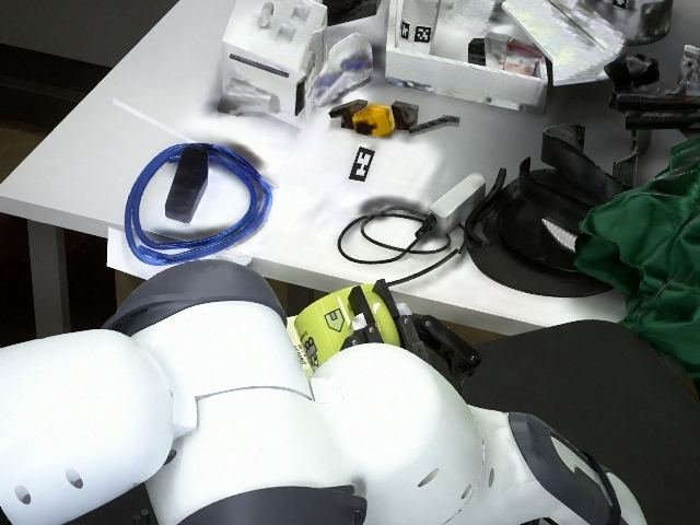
the spot at (627, 101) to the charger @ (459, 198) dist:
21 centimeters
the spot at (473, 354) to the spot at (496, 456) dist:
38 centimeters
the spot at (399, 286) to the spot at (111, 128) dist:
43 centimeters
the spot at (225, 203) to the spot at (606, 474) dist:
82 centimeters
camera depth of the charger @ (459, 198):
236 centimeters
